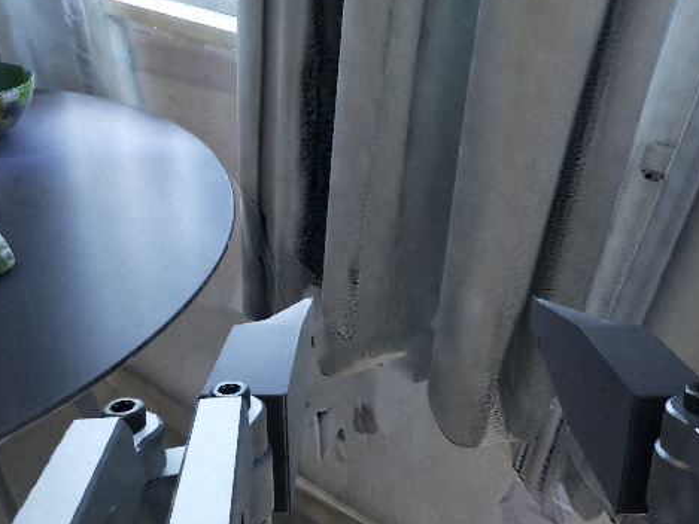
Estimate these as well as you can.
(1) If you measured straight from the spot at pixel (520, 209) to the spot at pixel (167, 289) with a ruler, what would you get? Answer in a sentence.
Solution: From the spot at pixel (520, 209) to the spot at pixel (167, 289) it is 12.0 inches.
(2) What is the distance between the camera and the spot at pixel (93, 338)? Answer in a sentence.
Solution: The estimated depth of the spot at pixel (93, 338) from the camera is 18.7 inches.
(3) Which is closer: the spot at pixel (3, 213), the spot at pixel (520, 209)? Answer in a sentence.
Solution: Comparing the spot at pixel (3, 213) with the spot at pixel (520, 209), the nearer to the camera is the spot at pixel (520, 209).
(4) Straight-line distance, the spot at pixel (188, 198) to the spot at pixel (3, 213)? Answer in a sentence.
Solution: The segment joining the spot at pixel (188, 198) and the spot at pixel (3, 213) has a length of 6.9 inches.
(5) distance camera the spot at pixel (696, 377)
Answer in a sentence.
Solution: Measured from the camera, the spot at pixel (696, 377) is 3.7 inches away.
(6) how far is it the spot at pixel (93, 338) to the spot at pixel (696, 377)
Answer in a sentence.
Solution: distance from the spot at pixel (93, 338) to the spot at pixel (696, 377) is roughly 17.9 inches
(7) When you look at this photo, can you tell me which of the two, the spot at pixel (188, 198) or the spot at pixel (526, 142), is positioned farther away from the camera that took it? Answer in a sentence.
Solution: Of the spot at pixel (188, 198) and the spot at pixel (526, 142), the one with the larger depth is the spot at pixel (188, 198).
